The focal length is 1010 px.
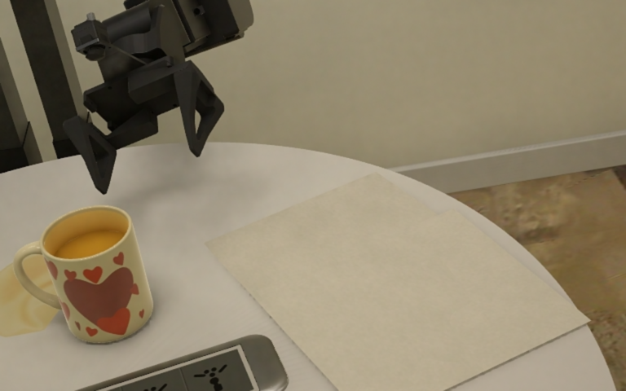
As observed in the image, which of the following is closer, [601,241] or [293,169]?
[293,169]

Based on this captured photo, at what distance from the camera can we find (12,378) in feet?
2.917

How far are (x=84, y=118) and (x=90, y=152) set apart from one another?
58.8 centimetres

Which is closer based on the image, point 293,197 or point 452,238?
point 452,238

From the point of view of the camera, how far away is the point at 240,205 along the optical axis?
106.9 centimetres

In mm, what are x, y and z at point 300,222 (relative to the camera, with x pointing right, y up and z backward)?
(-13, -28, -1028)

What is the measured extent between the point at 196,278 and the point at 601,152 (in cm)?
153.0

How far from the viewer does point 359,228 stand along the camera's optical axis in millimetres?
1005

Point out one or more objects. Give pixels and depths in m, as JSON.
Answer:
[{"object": "cream rectangular sheet", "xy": [374, 309], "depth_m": 0.900}]

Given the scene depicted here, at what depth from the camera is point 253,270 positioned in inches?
38.22

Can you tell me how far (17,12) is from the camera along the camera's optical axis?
1.398 metres

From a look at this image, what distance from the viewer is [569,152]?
227.8cm

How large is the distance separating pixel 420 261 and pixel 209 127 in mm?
238

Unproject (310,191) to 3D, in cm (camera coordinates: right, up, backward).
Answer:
(-0.2, 0.5, -107.6)

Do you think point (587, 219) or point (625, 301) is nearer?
point (625, 301)

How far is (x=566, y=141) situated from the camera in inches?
89.43

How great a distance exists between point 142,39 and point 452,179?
1373mm

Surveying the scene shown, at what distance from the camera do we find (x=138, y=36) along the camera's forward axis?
3.306ft
